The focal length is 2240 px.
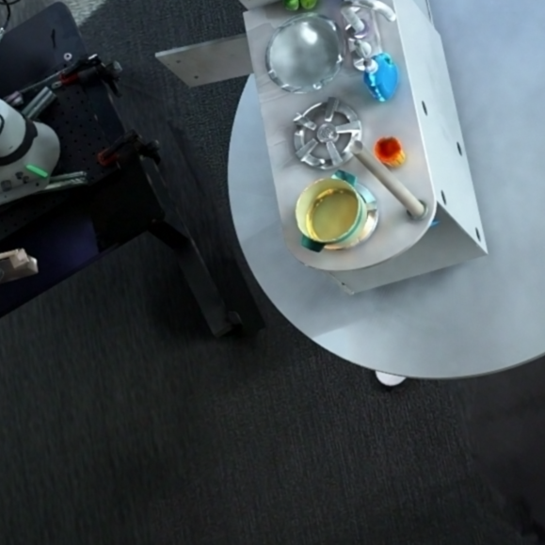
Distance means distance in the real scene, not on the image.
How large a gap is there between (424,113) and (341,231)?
30.7cm

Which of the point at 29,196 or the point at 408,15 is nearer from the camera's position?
the point at 408,15

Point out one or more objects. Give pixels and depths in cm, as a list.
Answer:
- toy pot (319, 209): 421.0 cm
- blue soap bottle (386, 82): 420.1 cm
- sink basin (320, 40): 439.7 cm

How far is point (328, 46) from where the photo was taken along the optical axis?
4390mm

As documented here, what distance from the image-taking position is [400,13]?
171.22 inches

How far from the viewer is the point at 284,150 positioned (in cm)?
430.2

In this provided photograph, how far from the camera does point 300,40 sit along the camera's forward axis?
173.45 inches

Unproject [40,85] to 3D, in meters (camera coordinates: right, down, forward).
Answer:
(-0.518, -0.417, 4.985)

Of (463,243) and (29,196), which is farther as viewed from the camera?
(29,196)

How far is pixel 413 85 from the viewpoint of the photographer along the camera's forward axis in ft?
14.032

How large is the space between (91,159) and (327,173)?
822mm

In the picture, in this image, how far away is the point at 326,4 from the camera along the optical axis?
4358mm

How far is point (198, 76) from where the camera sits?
4.681 m

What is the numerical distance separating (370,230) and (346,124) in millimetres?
214

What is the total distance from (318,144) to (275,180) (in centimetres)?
10.8

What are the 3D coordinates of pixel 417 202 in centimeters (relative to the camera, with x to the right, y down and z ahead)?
(26.7, -12.8, 412.4)

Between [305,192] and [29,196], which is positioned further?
[29,196]

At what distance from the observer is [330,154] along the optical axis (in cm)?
423.6
